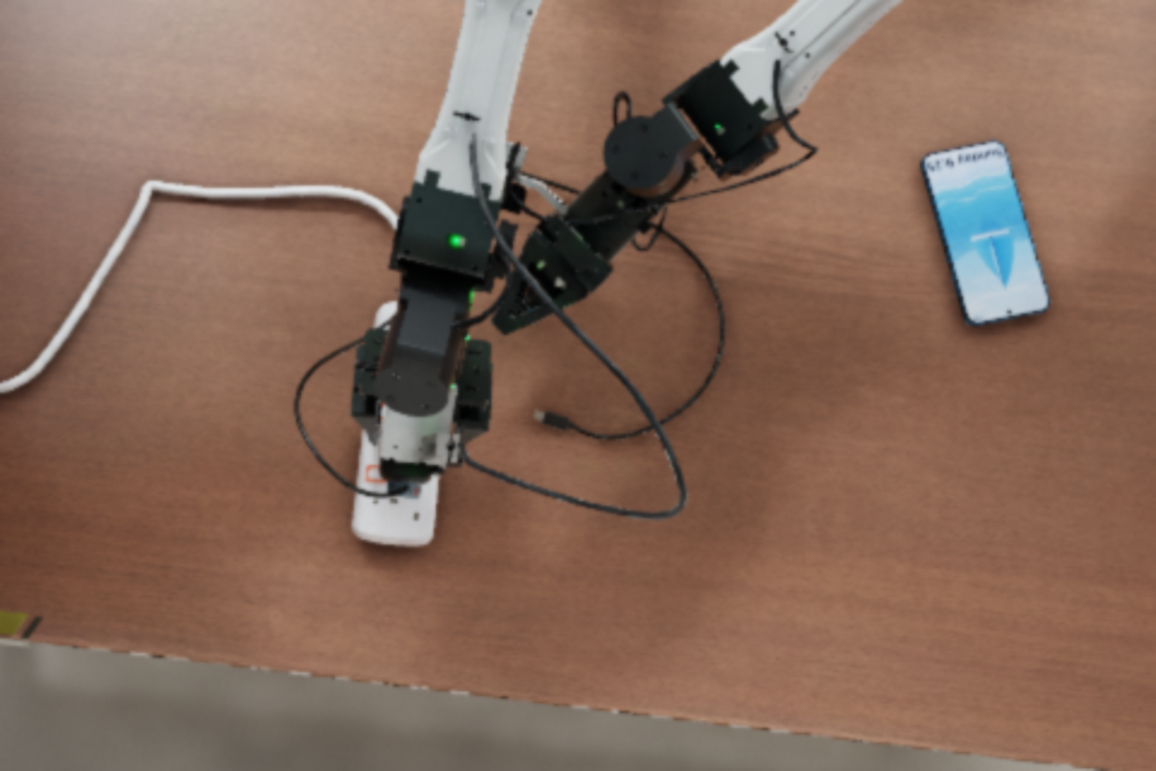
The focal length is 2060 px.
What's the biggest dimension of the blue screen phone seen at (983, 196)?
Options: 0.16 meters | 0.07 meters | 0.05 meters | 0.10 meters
0.16 meters

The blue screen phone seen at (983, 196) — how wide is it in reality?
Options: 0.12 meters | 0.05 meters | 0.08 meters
0.08 meters

